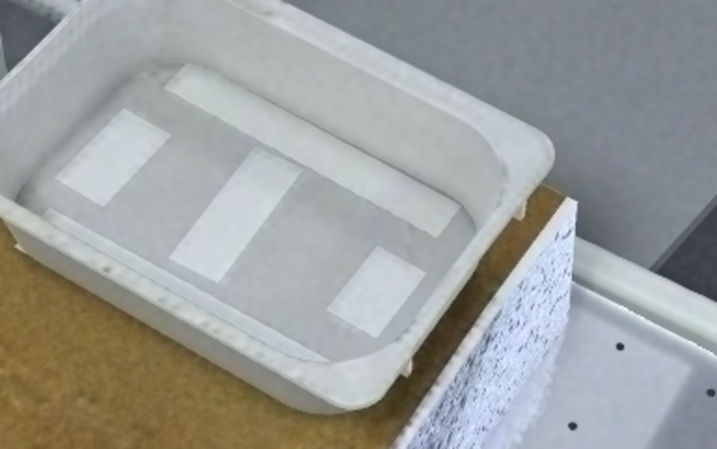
**What's the distance from my viewpoint to the white plastic tub at (364, 224), in meters? Return JSON.**
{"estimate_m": 1.29}

**please estimate depth for the spot at (408, 233)
Report lengths in meters. Return JSON.**
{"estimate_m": 1.29}

**If you measured straight from the white plastic tub at (364, 224) to the spot at (689, 431) with a ruler, what would you get, in meters? Return JSON.**
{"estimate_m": 0.37}

**How far off is the spot at (187, 285) from whoever took this picture, in meters? Return JSON.**
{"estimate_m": 1.26}

**Tell me if the spot at (347, 366) is nearer to the camera than 2.7 m. Return JSON.**
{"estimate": true}

**I want to know how far the spot at (28, 446) is from the camera. Report lengths in meters. Return JSON.**
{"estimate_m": 1.18}

**I want the one farther from the camera, the spot at (621, 90) or the spot at (25, 328). Return JSON.**
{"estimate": "spot at (621, 90)"}

**Depth reading at the spot at (689, 431), in meters? Return JSON.**
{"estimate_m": 1.39}

